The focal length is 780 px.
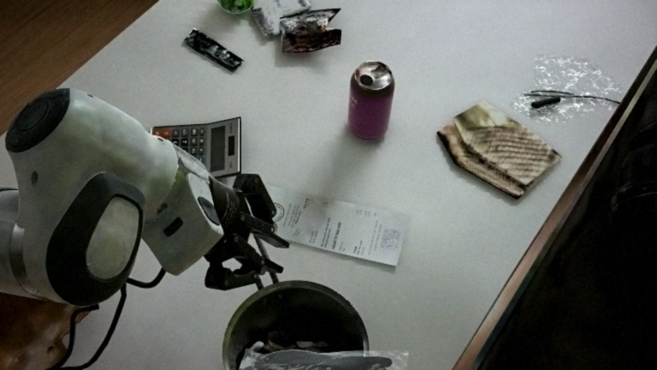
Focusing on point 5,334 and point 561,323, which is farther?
point 561,323

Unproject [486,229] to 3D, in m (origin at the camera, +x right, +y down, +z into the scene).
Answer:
(0.230, 0.064, 1.129)

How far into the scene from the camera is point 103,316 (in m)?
1.040

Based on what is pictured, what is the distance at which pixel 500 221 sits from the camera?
1.136 m

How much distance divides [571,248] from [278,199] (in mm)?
550

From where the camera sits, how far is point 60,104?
63.5 cm

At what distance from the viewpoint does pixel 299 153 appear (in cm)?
119.3

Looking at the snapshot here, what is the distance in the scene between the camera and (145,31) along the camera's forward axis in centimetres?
132.3

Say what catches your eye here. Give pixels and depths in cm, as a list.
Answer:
- flat strip (220, 51): 129.6 cm
- till receipt (328, 220): 112.7 cm
- dark wrapper (298, 29): 130.6 cm
- metal pot (267, 311): 99.2 cm
- purple can (364, 122): 116.5 cm

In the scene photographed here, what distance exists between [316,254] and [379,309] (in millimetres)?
120

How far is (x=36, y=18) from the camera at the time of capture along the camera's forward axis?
2.336m

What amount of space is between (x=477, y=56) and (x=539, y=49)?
0.359ft

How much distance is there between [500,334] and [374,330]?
32.4 cm

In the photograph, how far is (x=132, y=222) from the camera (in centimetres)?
66.2

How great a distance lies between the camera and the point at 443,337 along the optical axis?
1037mm

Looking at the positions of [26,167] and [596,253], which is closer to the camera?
[26,167]

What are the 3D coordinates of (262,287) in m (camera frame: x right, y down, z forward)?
(-0.082, 0.127, 0.961)
